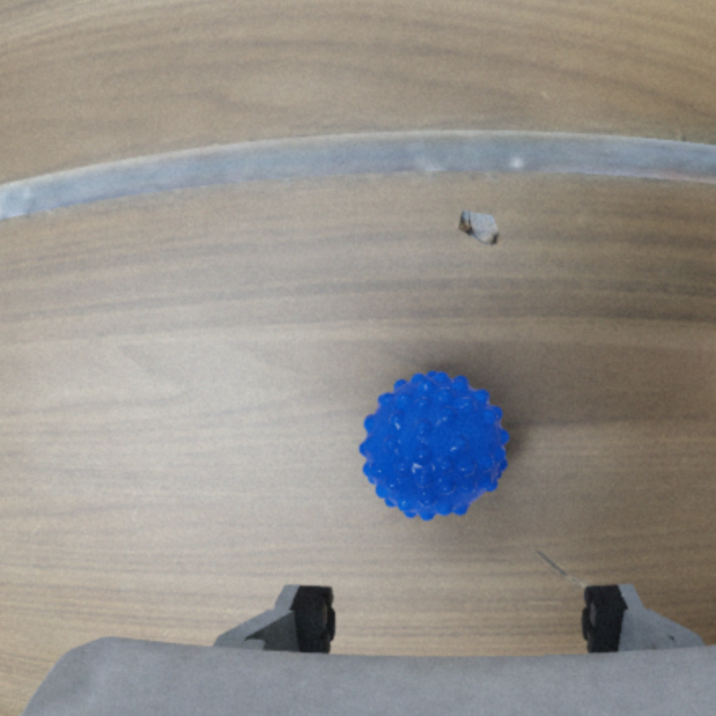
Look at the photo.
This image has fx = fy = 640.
### To grasp the blue spiky ball, what opening width is needed? In cm, please.
I'd say 5.9 cm.

### Work out how far the blue spiky ball is from the camera's viewpoint. In cm, please.
It's roughly 24.1 cm from the lens.

